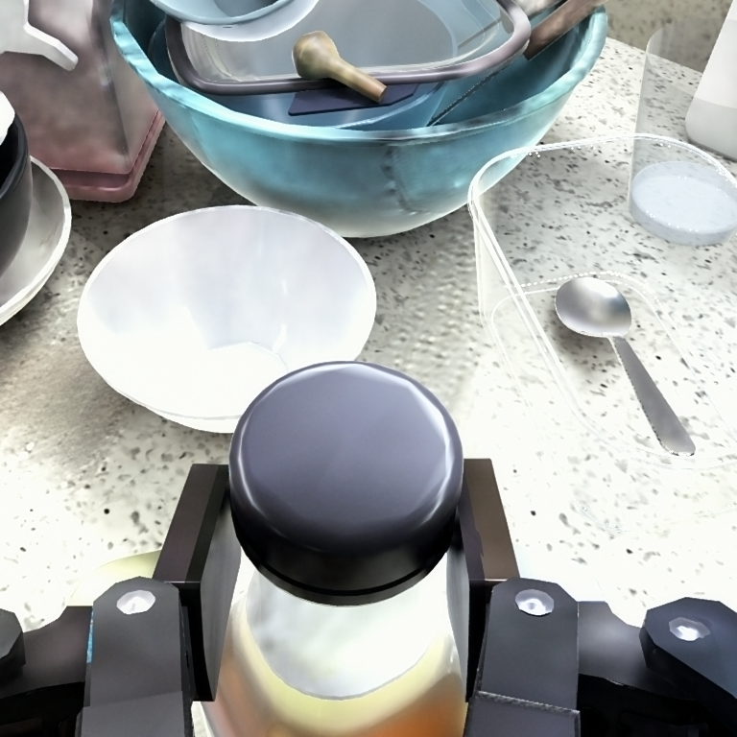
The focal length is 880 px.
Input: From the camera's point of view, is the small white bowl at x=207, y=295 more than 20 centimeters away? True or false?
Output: True.
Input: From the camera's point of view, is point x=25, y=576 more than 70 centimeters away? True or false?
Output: False.
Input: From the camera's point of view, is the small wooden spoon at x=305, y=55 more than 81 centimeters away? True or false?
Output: False.
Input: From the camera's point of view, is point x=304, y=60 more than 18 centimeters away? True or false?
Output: True.
